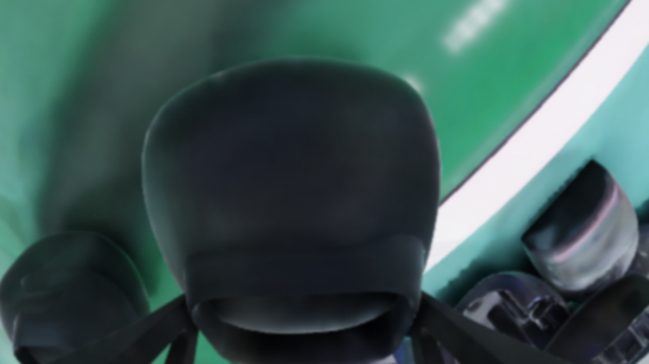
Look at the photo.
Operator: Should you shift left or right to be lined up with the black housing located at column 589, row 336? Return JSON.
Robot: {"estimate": "right"}
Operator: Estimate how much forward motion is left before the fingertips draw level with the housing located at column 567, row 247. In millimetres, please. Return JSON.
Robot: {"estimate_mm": 54}
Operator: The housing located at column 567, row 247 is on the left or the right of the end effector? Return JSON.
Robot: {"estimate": "right"}
